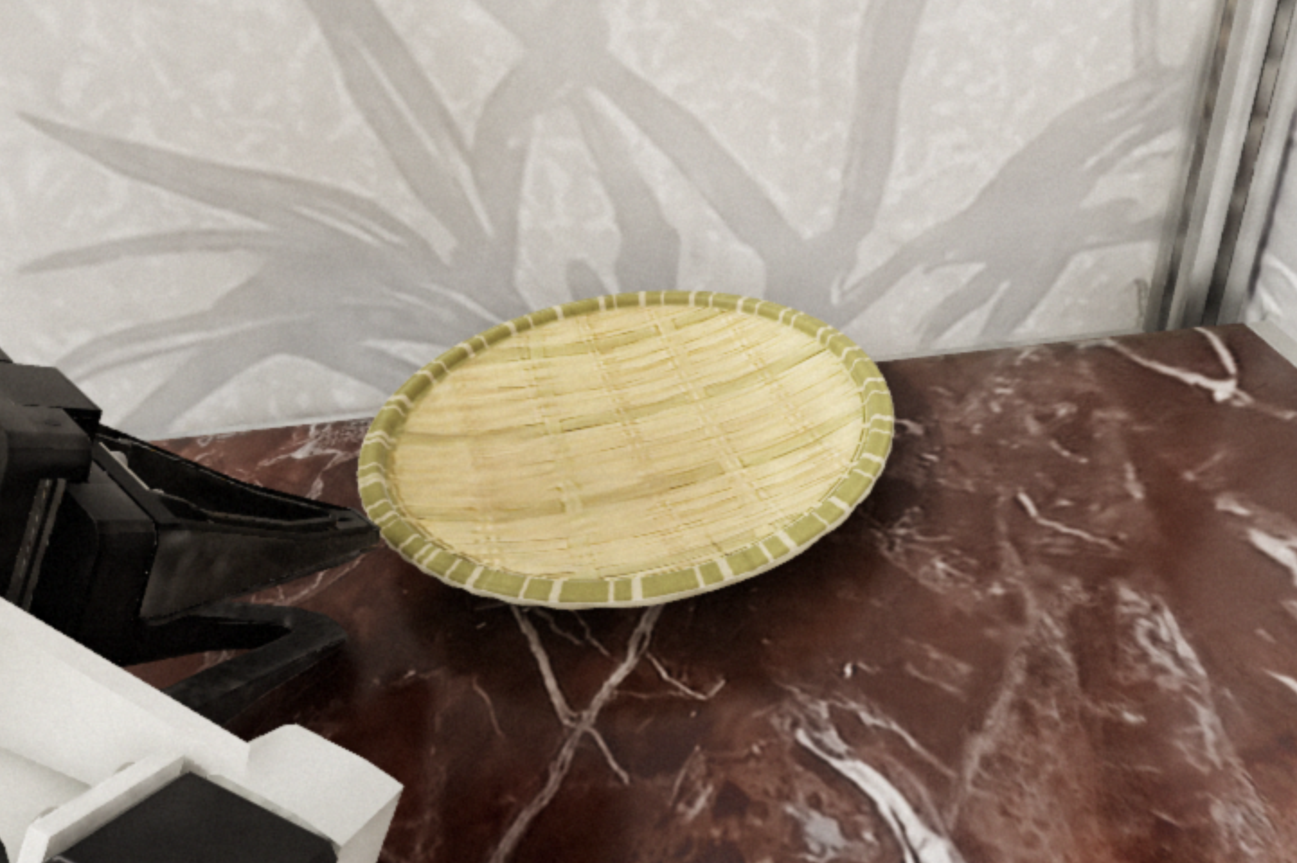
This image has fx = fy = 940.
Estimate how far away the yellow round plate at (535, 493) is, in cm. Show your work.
Physical span ~ 17.1 cm
Edges: (360, 494), (891, 406)
Span in the image = sqrt((891 - 360)**2 + (494 - 406)**2) = 538 px
Distance from the camera = focal length * physical span / span in the image = 940 * 17.1 / 538 = 29.9 cm
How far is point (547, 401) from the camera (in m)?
0.35
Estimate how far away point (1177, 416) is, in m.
0.34
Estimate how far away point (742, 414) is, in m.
0.34
